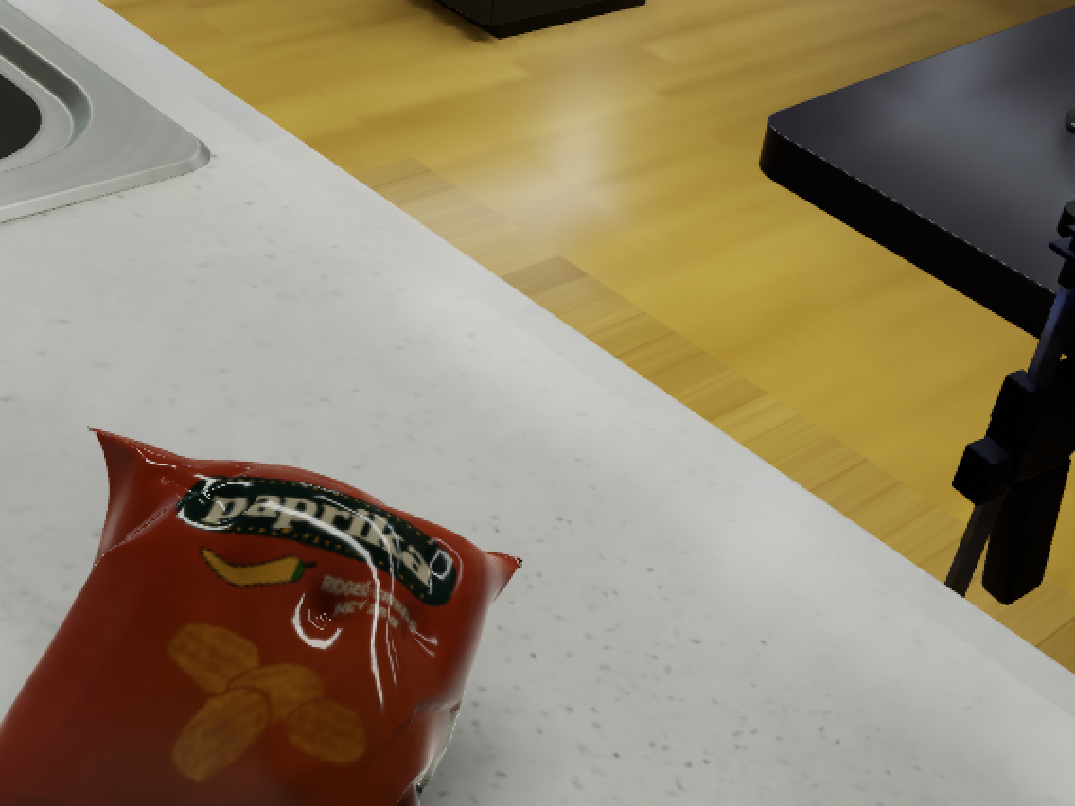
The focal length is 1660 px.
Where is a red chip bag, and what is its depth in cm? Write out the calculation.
Location: (288, 672)
Edges: (38, 662), (436, 766)
Apparent span = √((436 - 38)² + (766 - 662)²) = 411 px
True span ≈ 10.8 cm
Distance from the camera = focal length × true span / apparent span = 1660 × 10.8 / 411 = 43.6 cm
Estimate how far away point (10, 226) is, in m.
0.669
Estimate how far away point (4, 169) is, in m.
0.709
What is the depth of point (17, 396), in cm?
58.6
